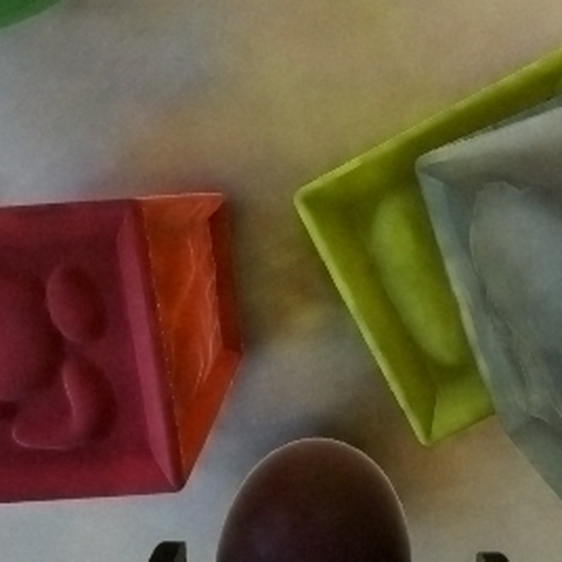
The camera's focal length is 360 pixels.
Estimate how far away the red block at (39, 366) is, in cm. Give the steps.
Real span ≈ 5.5 cm
Edge pixels: (29, 205), (48, 500)
Apparent span = √((48 − 29)² + (500 − 205)²) = 296 px
Depth = focal length × real span ÷ apparent span = 360 × 5.5 ÷ 296 = 6.7 cm
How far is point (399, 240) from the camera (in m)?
0.065
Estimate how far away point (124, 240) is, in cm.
6.4
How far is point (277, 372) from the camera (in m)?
0.124
